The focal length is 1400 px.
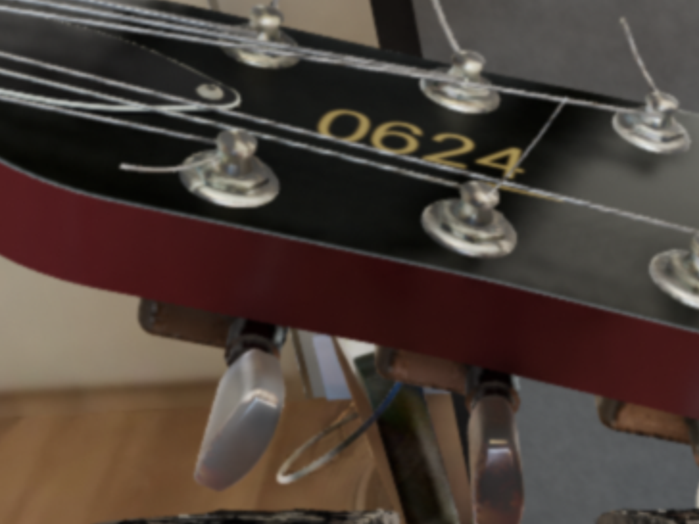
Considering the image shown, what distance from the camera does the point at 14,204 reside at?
19.6 centimetres

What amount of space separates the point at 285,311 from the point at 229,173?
21 mm

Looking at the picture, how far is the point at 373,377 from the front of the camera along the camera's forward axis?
1.272 metres

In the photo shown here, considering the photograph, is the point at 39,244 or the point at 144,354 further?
the point at 144,354

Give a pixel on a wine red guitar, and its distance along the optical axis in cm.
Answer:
(127, 160), 20.0 cm

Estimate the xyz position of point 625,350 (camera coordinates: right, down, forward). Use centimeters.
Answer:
(3.9, 1.3, 19.9)

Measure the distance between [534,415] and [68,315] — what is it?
3.775 feet

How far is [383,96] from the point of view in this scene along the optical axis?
23.5cm

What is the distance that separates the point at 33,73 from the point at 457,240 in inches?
2.71

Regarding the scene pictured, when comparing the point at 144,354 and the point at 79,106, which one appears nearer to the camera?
the point at 79,106

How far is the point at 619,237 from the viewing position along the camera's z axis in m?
0.213

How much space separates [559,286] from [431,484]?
1.166m

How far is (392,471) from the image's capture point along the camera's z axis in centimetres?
132.6

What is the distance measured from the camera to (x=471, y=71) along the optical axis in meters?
0.238

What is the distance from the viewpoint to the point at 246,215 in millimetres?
195

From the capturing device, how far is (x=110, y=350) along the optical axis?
164.9 centimetres

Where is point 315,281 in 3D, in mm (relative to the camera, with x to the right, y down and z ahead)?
(-5, 3, 197)

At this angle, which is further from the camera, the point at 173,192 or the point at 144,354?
the point at 144,354
